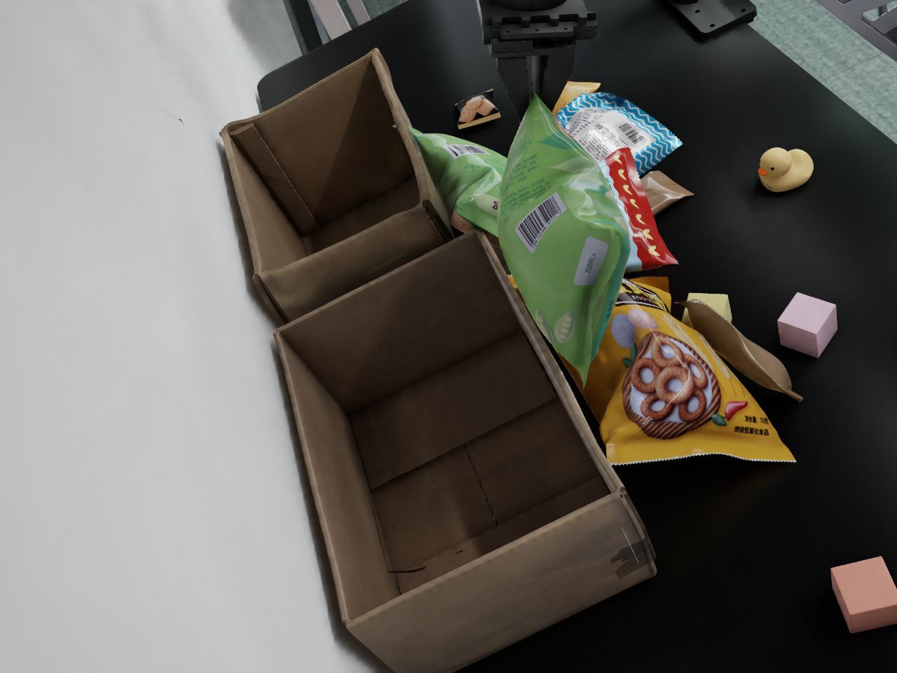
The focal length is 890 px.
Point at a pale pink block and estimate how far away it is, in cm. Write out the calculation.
Position in the image: (807, 320)
Endpoints: (797, 351), (816, 298)
Apparent size = sqrt((816 - 797)**2 + (351 - 298)**2) = 56 px
True size ~ 4.8 cm
Distance = focal length * true size / apparent size = 890 * 4.8 / 56 = 76.3 cm
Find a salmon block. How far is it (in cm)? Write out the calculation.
Position in the image: (858, 589)
Endpoints: (858, 561), (874, 628)
Apparent size = sqrt((874 - 858)**2 + (628 - 561)**2) = 69 px
True size ~ 4.8 cm
Distance = focal length * true size / apparent size = 890 * 4.8 / 69 = 61.9 cm
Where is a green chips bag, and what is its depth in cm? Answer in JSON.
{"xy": [578, 223], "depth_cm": 55.0}
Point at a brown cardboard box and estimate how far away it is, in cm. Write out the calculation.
Position in the image: (476, 431)
Endpoints: (350, 292), (525, 637)
Apparent size = sqrt((525 - 350)**2 + (637 - 292)**2) = 387 px
True size ~ 33.2 cm
Distance = focal length * true size / apparent size = 890 * 33.2 / 387 = 76.4 cm
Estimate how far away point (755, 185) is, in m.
0.903
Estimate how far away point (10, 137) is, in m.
0.494
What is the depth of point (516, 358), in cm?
86.8
